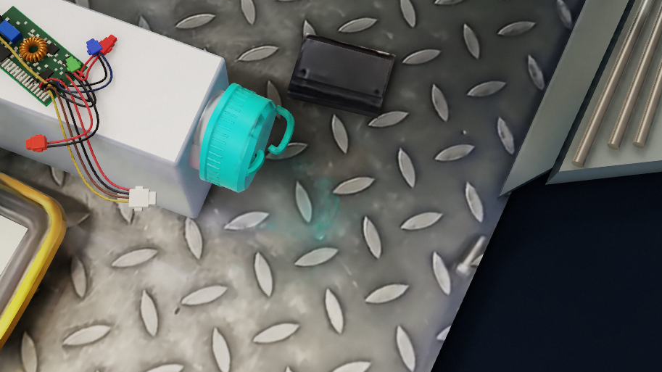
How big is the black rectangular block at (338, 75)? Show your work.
Real size ≈ 5.8 cm
Opposite edges: (295, 64), (386, 87)
Size in pixels = √((386 − 295)² + (87 − 64)²) = 94 px
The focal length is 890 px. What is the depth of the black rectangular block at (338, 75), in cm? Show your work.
Distance = focal length × real size ÷ size in pixels = 890 × 5.8 ÷ 94 = 54.9 cm
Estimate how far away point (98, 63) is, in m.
0.446
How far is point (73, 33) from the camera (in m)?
0.450
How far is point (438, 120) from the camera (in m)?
0.558
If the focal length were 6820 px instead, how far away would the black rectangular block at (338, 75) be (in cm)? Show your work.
Distance = focal length × real size ÷ size in pixels = 6820 × 5.8 ÷ 94 = 420.8 cm
